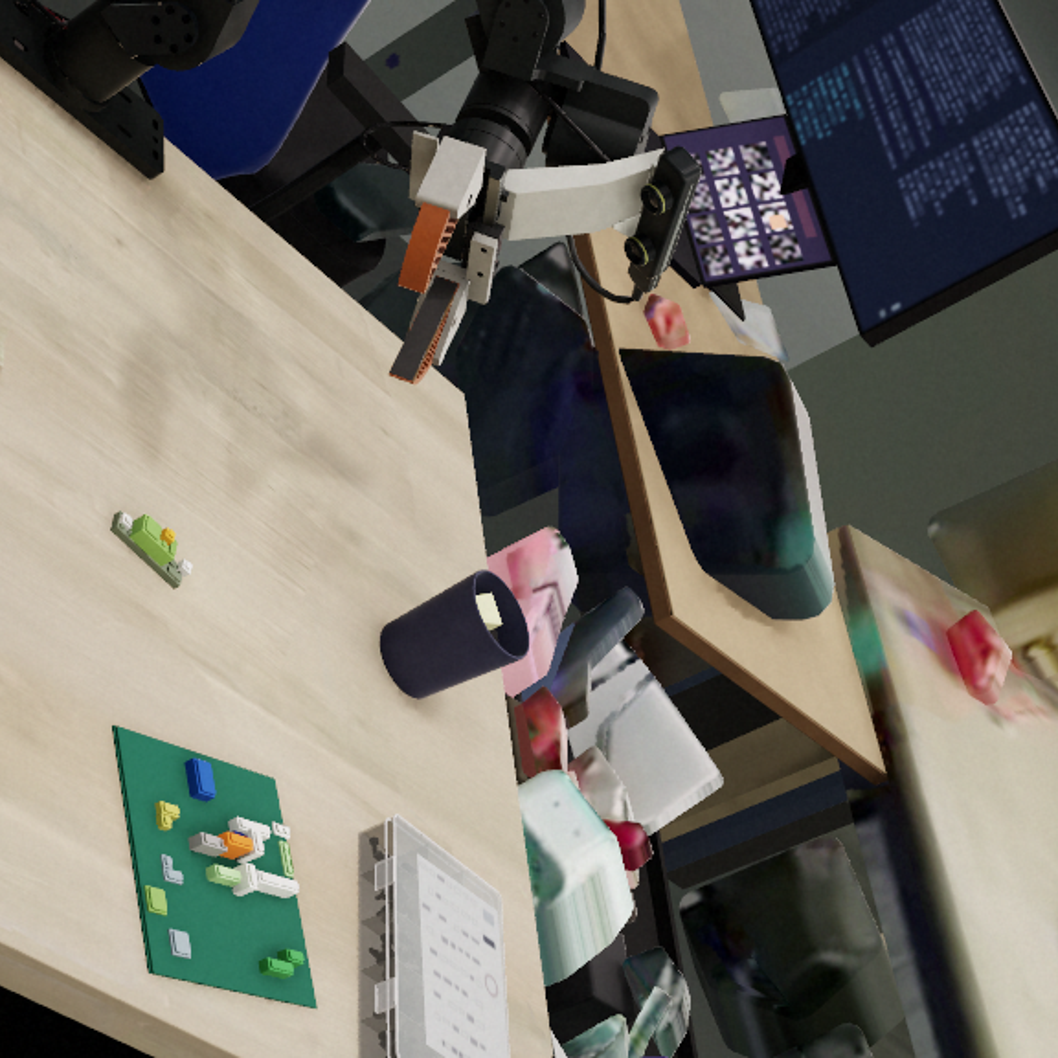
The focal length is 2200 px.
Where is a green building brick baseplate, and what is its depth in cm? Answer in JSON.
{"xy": [226, 836], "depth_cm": 135.8}
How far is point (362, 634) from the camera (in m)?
1.65
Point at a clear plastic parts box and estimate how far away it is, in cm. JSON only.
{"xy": [458, 954], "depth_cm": 149.1}
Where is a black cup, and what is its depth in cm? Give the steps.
Location: (412, 649)
Edges: (387, 671), (519, 605)
Size in pixels = sqrt((519 - 387)**2 + (671 - 605)**2) = 148 px
Actual size ~ 11.3 cm
Depth = focal length * actual size / size in pixels = 2200 * 11.3 / 148 = 168.0 cm
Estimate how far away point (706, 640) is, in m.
2.43
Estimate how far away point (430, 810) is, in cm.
161.4
